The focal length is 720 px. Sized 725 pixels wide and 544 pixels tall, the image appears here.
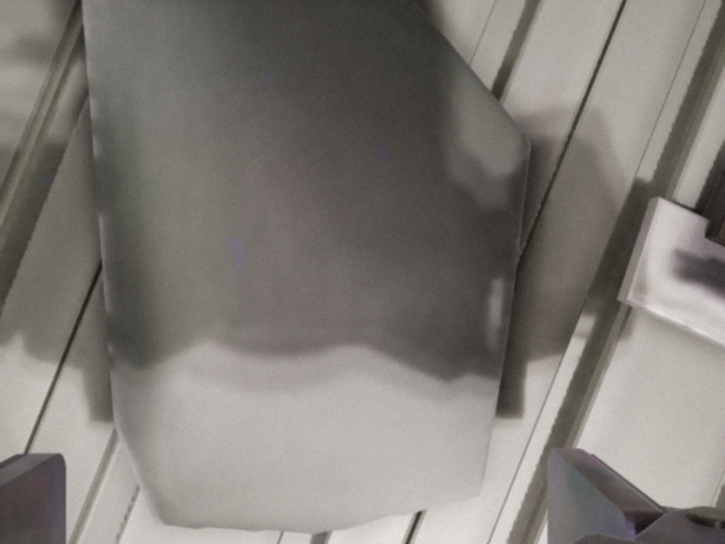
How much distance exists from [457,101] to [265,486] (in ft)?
0.295

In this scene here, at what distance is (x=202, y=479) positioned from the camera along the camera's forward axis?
0.497ft

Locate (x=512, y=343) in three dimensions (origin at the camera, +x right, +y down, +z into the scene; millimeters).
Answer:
(35, 17, 167)

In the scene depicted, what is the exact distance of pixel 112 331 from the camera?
0.159 meters

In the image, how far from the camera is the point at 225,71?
5.86 inches

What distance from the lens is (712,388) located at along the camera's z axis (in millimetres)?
167

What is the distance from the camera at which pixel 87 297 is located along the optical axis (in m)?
0.167

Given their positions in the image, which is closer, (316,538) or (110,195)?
(110,195)

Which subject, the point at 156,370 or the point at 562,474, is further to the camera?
the point at 156,370

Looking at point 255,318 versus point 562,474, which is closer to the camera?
point 562,474

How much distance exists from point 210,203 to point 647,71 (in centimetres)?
10.4

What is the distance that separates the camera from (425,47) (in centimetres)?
15.1

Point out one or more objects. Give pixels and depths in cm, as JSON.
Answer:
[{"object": "grey faceted block", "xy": [300, 300], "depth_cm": 14.9}]

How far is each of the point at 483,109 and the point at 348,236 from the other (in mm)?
39

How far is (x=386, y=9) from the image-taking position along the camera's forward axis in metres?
0.151

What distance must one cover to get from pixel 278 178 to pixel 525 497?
0.328 ft

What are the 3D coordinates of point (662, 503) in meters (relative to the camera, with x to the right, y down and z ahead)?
(0.070, 0.054, 0.167)

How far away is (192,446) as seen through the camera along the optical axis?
151 mm
